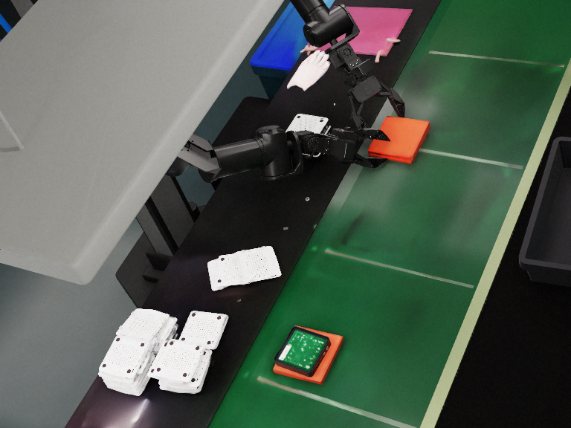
I want to know how far the white plastic cover at (265, 252) is from the camera. 2.38 m
How far is the point at (331, 34) from where the picture was taken? 2.52 m
Which has more distance from the camera: the point at (44, 304) or the point at (511, 375)? The point at (44, 304)
Estimate depth: the point at (206, 327). 2.26 m
I'd like the distance from the camera to the point at (99, 140). 1.13 m
How far into the scene is the point at (357, 15), counting from the camera? 2.95 m
Check whether the distance from the camera to the point at (152, 399) is below 5 m. Yes or no? Yes
